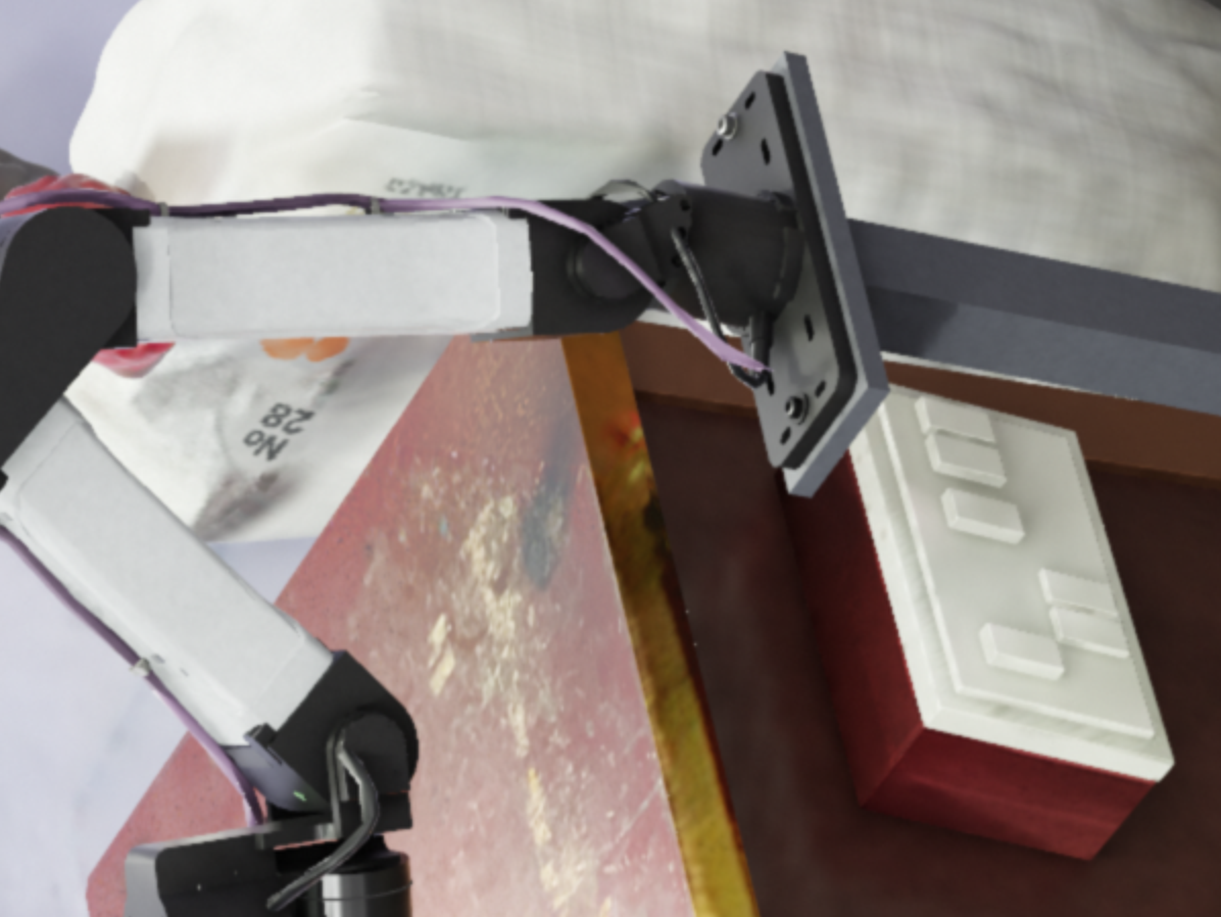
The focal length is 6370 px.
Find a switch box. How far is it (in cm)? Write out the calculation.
Pixel: (932, 666)
Edges: (897, 386), (1036, 847)
Size in the image = sqrt((1036 - 897)^2 + (847 - 386)^2) = 481 px
Real size ≈ 24.8 cm
Distance from the camera = focal length * real size / size in the image = 6370 * 24.8 / 481 = 328.4 cm
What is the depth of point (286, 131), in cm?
399.9
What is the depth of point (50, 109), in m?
4.59
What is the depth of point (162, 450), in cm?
427.0
